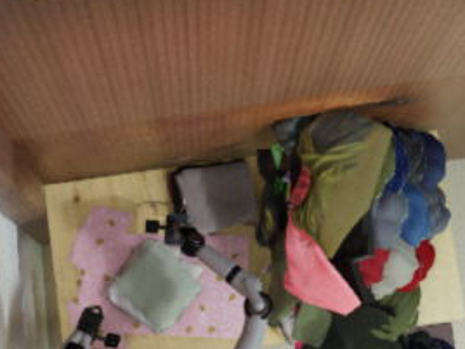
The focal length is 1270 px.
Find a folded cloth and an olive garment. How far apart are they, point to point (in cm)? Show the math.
Folded cloth: at (148, 285), depth: about 418.0 cm
Olive garment: at (349, 165), depth: about 380.3 cm
Gap across the image: about 69.7 cm
Depth gap = 418.0 - 380.3 = 37.7 cm
Distance = sqrt(gap across the image^2 + depth gap^2) = sqrt(69.7^2 + 37.7^2) = 79.2 cm
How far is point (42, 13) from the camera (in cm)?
253.6
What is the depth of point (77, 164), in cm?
407.9
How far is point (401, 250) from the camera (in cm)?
398.9
